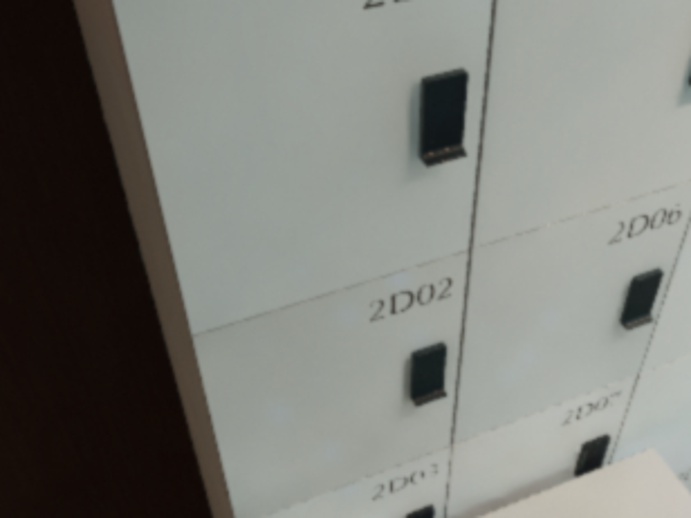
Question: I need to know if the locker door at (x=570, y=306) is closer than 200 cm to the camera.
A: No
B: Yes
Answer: B

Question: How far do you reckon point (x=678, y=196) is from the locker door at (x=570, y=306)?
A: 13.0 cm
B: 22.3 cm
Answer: B

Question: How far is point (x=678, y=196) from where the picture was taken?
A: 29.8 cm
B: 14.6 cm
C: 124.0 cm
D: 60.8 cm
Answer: C

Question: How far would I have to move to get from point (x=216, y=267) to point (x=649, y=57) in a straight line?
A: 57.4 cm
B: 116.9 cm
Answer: A

